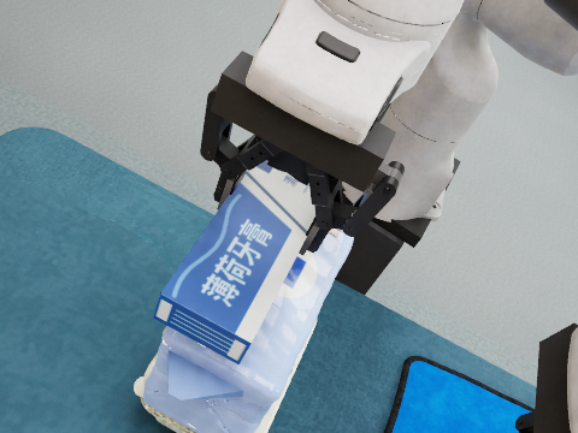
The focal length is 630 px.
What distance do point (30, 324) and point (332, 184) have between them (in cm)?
37.1

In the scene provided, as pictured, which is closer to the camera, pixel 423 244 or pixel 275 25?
pixel 275 25

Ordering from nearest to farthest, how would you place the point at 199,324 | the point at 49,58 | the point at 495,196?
1. the point at 199,324
2. the point at 49,58
3. the point at 495,196

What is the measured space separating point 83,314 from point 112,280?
0.169ft

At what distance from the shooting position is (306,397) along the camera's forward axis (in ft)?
2.220

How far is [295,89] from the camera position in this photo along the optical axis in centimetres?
28.9

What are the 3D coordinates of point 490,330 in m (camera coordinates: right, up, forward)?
(0.574, -0.324, 1.808)

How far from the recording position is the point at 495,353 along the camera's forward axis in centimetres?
176.0

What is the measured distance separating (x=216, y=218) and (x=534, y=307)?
66.97 inches

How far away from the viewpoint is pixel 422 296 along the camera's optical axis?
1804 millimetres

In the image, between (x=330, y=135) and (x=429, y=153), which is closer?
(x=330, y=135)

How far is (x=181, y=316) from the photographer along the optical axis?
398 mm

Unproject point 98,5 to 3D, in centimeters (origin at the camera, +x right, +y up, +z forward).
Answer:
(-65.6, 72.7, 216.7)

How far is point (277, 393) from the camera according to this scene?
44.5 cm

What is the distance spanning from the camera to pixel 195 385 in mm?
446

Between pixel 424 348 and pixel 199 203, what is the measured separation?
1.085m

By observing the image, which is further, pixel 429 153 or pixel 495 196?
pixel 495 196

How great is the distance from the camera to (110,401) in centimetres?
60.7

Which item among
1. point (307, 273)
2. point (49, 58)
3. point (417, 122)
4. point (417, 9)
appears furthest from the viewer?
point (49, 58)

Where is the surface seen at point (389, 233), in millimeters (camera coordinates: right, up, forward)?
(139, -24, 877)

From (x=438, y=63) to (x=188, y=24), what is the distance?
67.64 inches

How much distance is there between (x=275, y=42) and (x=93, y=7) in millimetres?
2069

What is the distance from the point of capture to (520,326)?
1.855 meters
